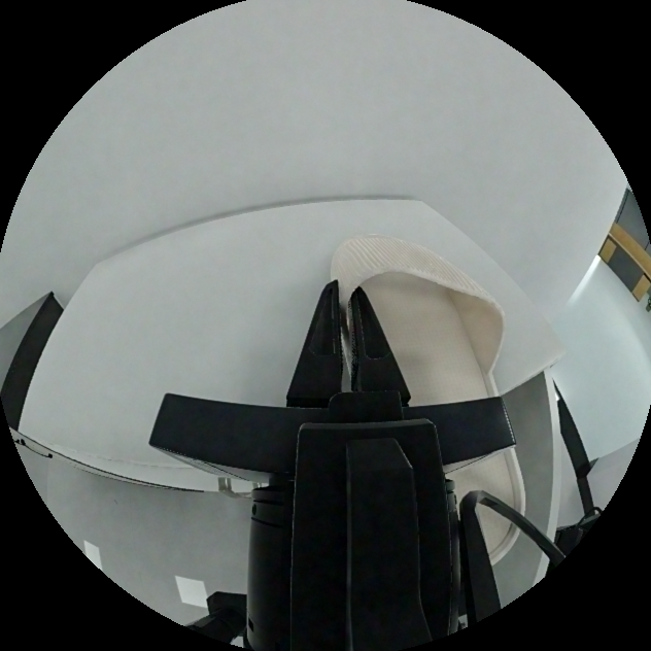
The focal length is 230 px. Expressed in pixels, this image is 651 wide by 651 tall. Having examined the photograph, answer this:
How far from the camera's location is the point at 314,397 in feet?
0.212

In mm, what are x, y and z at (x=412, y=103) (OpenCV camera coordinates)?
(123, -314, 200)

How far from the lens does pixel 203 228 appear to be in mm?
277

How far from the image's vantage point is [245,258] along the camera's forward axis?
0.702 feet

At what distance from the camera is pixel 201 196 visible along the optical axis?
25.7 cm

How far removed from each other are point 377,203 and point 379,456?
35.0 centimetres

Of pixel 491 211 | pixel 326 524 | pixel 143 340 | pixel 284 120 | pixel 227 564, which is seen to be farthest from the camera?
pixel 227 564

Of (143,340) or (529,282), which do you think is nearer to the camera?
(143,340)

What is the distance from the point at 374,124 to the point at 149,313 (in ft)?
1.165

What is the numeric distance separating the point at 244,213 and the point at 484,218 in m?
0.468

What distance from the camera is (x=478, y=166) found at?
280 mm

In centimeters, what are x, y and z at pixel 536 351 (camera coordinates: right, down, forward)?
(17.2, 2.2, 13.1)

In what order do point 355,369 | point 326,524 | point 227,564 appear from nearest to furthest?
1. point 326,524
2. point 355,369
3. point 227,564

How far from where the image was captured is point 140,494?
2.106 feet

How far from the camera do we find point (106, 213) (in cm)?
21.3

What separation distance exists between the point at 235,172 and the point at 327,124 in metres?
0.139

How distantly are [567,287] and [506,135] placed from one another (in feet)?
3.433

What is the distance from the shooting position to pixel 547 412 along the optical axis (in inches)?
4.47

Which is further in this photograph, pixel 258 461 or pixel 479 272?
pixel 479 272

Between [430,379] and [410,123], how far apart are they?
1.137 ft

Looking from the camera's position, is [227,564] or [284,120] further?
[227,564]

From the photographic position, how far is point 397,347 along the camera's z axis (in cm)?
13.1

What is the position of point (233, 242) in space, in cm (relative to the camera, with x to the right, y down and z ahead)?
(-10.6, -9.5, 23.8)
